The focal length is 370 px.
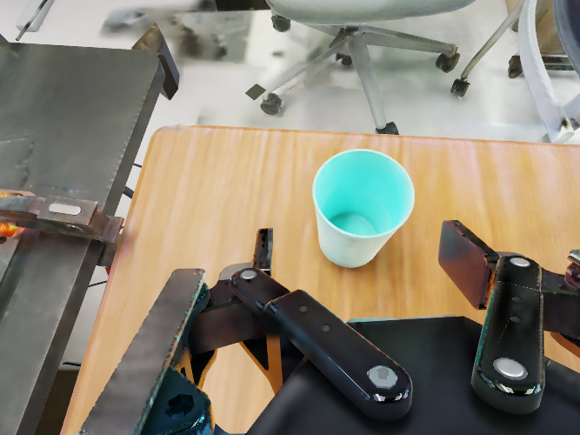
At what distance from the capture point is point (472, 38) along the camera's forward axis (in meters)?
1.348

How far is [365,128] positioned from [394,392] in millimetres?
1202

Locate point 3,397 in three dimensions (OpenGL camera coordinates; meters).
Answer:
(-0.169, -0.106, -0.216)

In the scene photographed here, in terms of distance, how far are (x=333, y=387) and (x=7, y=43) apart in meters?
0.432

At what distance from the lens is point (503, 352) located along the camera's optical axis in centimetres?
7.7

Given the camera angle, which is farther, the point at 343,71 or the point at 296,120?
the point at 343,71

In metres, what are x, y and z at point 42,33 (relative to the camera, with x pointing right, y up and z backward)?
(-0.991, 0.736, -1.457)

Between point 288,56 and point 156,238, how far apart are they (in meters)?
1.262

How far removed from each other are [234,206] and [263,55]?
4.123 feet

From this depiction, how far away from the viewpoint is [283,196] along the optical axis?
255 millimetres

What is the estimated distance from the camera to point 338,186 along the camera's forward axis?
21.3 centimetres

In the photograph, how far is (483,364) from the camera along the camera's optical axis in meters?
0.075

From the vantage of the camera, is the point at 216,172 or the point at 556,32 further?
the point at 556,32

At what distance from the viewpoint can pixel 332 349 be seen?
0.080m

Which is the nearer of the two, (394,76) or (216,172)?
(216,172)

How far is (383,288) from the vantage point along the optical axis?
226mm

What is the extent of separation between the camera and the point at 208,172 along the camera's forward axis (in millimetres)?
265
